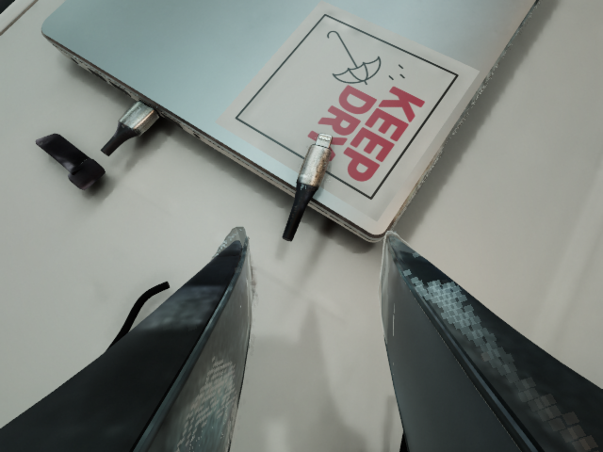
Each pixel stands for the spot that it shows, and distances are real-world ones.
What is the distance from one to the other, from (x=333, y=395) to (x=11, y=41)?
11.52 inches

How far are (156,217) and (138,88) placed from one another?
0.066 metres

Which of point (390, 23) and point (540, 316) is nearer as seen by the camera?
point (540, 316)

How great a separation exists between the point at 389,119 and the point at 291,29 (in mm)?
74

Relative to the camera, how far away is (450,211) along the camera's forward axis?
0.161m

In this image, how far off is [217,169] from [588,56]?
0.680 ft

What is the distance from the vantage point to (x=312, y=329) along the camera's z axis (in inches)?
5.89

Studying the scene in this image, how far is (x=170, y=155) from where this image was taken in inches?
7.26

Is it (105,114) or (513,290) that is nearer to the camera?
(513,290)

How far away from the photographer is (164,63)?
6.94 inches

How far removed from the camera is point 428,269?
6.4 cm

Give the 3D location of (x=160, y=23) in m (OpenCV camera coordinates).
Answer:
(-0.077, -0.111, 0.186)

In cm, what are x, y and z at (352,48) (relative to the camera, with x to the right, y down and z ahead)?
(2.6, -8.9, 16.9)

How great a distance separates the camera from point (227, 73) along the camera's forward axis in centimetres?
17.1

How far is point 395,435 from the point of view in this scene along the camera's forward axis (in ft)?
0.440

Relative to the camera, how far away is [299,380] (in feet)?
0.471

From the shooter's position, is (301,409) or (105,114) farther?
(105,114)
